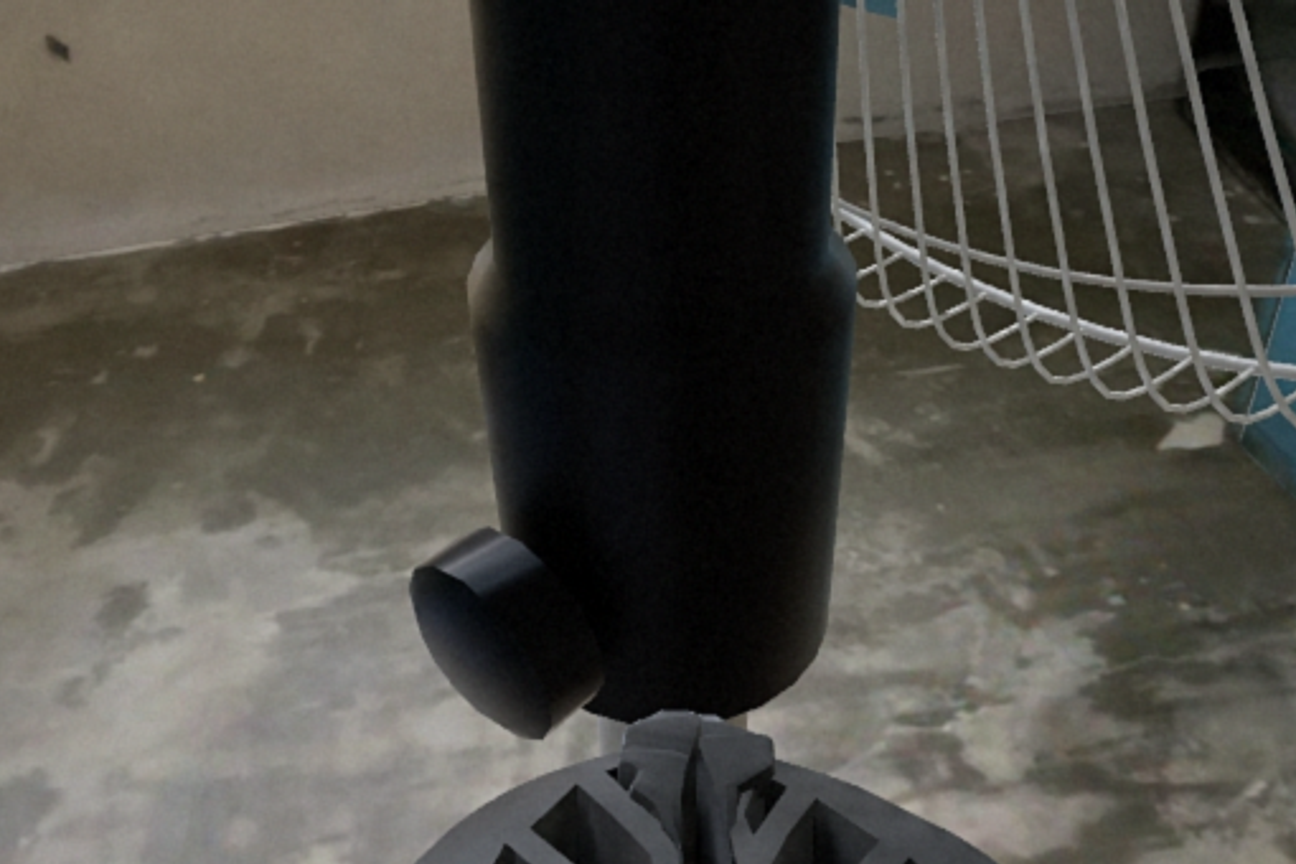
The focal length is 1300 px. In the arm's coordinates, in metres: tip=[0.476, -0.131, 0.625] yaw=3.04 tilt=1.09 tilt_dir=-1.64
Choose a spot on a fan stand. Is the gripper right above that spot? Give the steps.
Fan stand: pixel (613, 430)
Spot straight below the gripper: below the image
Gap right in the image ~ -0.005 m
Gap up in the image ~ 0.046 m
Image right, in the arm's axes = (cos(yaw), sin(yaw)) = (cos(3.04), sin(3.04)) = (-0.995, 0.101)
Image up, in the arm's axes = (-sin(yaw), cos(yaw)) = (-0.101, -0.995)
Move = gap right * image right + gap up * image up = -0.005 * (-0.995, 0.101) + 0.046 * (-0.101, -0.995) = (0.000, -0.046) m
Target = tip + move = (0.476, -0.131) + (0.000, -0.046) = (0.476, -0.177) m
Distance to move = sqrt(0.000**2 + (-0.046)**2) = 0.046 m
Lined up (within 0.02 m)? 0.046 >= 0.02, so no
